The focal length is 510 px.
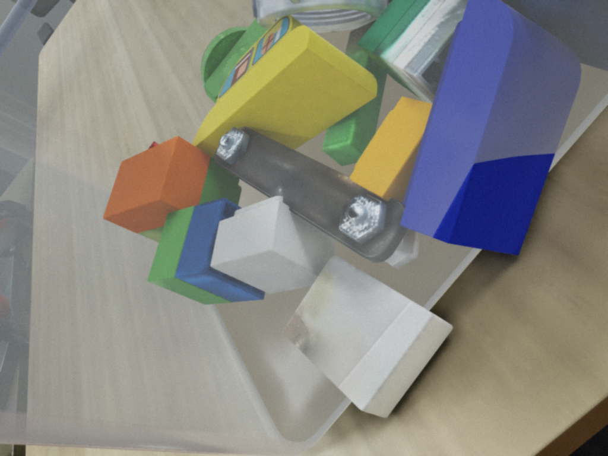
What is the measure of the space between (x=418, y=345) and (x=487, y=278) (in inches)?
1.20

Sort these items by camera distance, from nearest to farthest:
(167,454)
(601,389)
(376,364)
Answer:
(601,389) → (376,364) → (167,454)

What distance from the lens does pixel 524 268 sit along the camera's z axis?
0.14m

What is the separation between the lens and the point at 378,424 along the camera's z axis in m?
0.15

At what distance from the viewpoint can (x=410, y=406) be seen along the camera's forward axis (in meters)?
0.15

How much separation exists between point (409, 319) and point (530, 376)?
3.4 cm

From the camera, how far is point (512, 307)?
0.14 meters

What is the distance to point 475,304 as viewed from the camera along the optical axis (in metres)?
0.15

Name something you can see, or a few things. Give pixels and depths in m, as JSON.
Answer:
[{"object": "dark blue brick", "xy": [506, 195], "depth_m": 0.137}, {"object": "white block", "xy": [415, 344], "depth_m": 0.141}]

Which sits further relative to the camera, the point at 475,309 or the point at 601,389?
the point at 475,309

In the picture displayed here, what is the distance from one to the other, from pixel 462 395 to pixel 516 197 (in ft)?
0.19

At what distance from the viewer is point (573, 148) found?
0.15m

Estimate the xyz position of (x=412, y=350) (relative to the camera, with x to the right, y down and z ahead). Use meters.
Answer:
(0.030, 0.034, 0.141)

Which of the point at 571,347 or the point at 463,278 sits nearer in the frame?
the point at 571,347

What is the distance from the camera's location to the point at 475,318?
14.8cm

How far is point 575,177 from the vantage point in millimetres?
146

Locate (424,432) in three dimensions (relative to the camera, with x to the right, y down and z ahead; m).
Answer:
(0.034, 0.058, 0.144)

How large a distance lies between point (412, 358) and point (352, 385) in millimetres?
19
